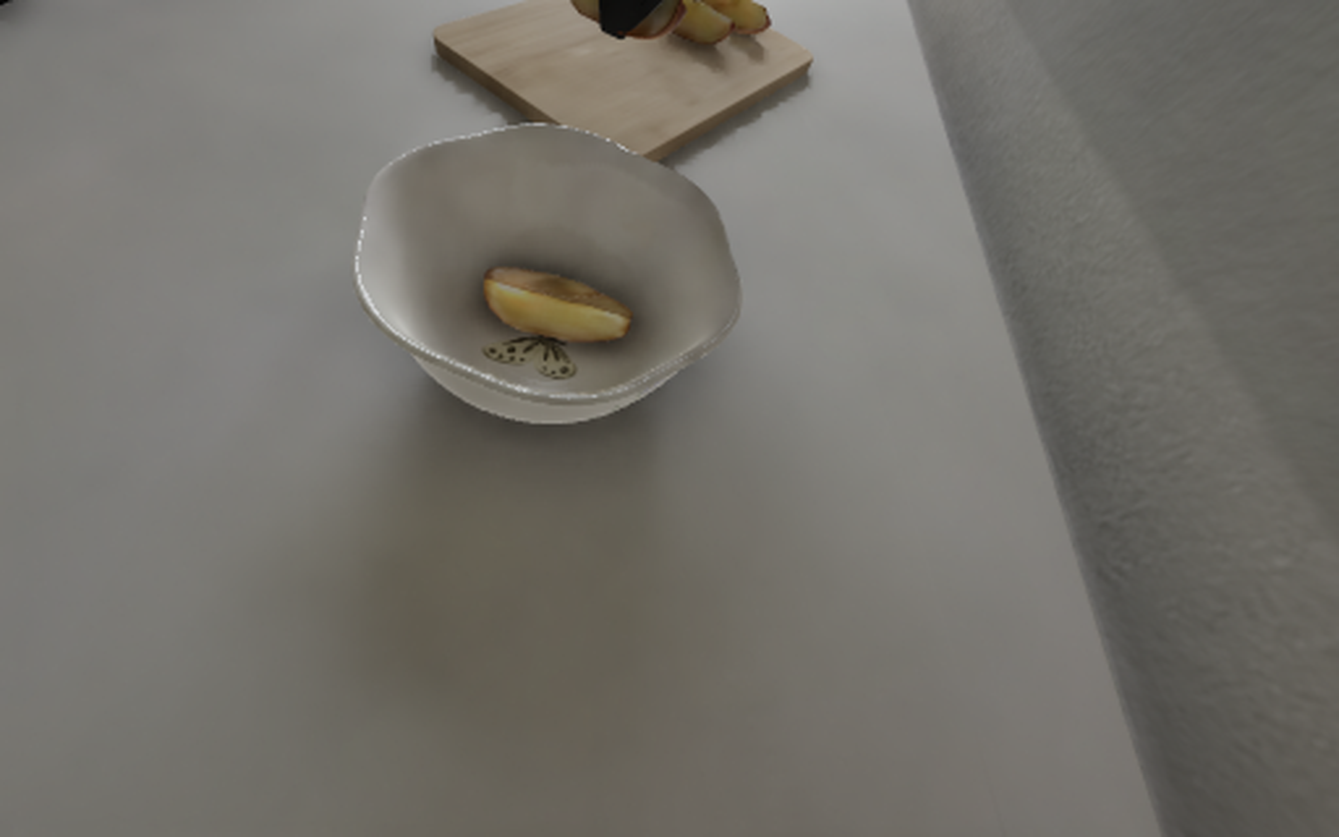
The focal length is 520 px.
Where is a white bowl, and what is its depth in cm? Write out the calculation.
Position in the image: (424, 213)
Edge pixels: (366, 311), (726, 235)
Apparent size = √((726 − 366)² + (311 − 235)²) = 368 px
Physical size ≈ 11.8 cm
Distance from the camera = focal length × physical size / apparent size = 520 × 11.8 / 368 = 16.7 cm
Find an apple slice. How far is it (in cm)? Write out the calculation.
Position in the image: (537, 299)
Edge pixels: (483, 291), (629, 322)
Apparent size = √((629 − 483)² + (322 − 291)²) = 149 px
Physical size ≈ 5.5 cm
Distance from the camera = focal length × physical size / apparent size = 520 × 5.5 / 149 = 19.2 cm
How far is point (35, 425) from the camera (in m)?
0.163
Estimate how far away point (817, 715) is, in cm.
16.5
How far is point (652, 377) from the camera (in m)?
0.148
